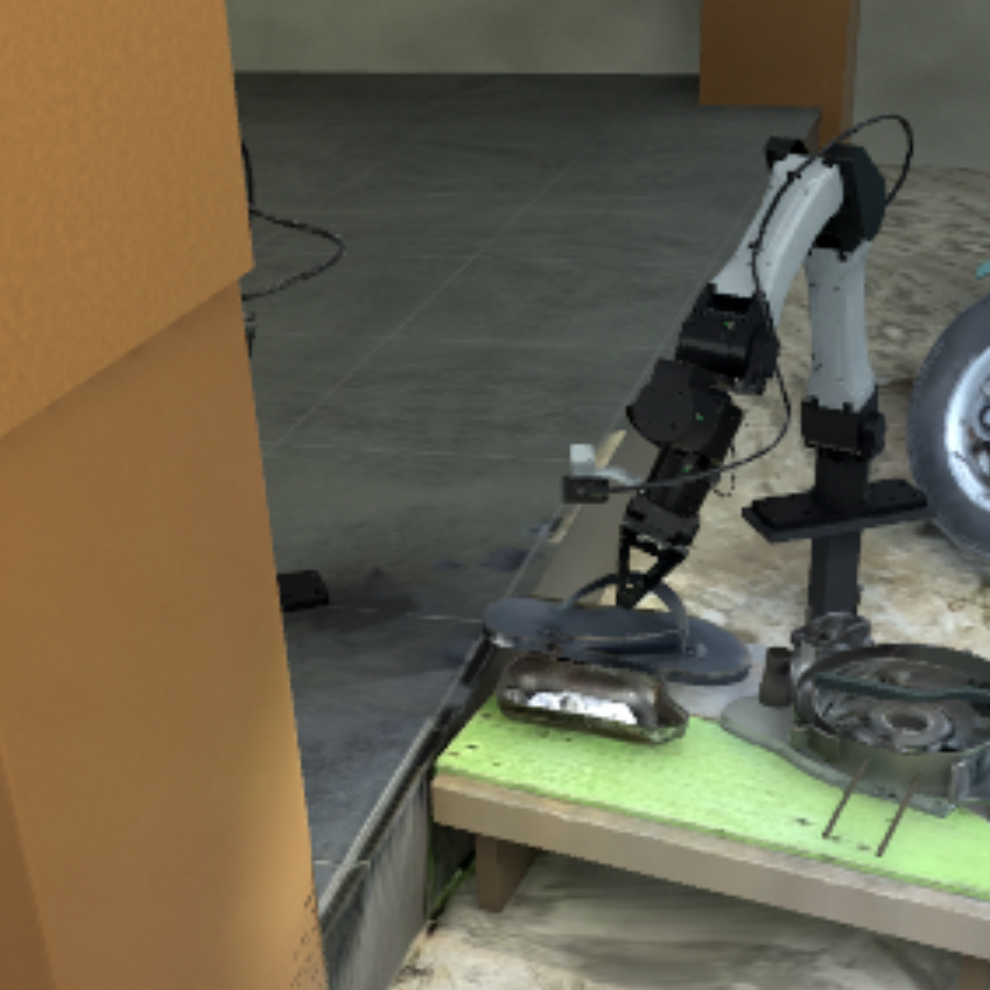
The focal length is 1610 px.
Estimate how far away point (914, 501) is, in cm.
185.2
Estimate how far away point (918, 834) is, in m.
1.34
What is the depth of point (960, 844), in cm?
133.2
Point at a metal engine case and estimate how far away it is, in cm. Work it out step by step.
Position in the image: (522, 673)
Edge pixels: (497, 682), (688, 717)
Apparent size = √((688 − 497)² + (717 − 682)²) = 194 px
True size ≈ 18.3 cm
Depth = focal length × true size ÷ apparent size = 1610 × 18.3 ÷ 194 = 151.9 cm
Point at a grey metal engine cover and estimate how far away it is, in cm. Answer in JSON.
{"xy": [886, 750], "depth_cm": 135.7}
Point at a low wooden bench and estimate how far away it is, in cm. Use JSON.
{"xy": [529, 774], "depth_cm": 140.3}
